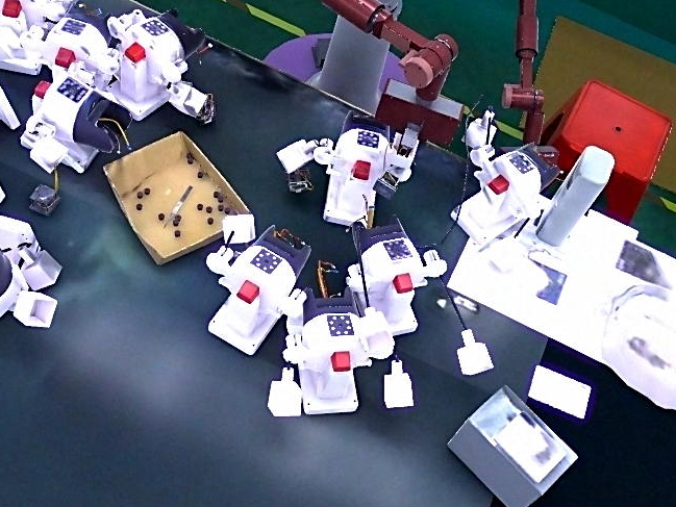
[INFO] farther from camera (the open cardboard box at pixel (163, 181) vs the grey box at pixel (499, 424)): The open cardboard box.
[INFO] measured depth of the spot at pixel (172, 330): 1.87 m.
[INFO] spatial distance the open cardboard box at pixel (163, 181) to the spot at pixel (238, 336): 0.41 m.
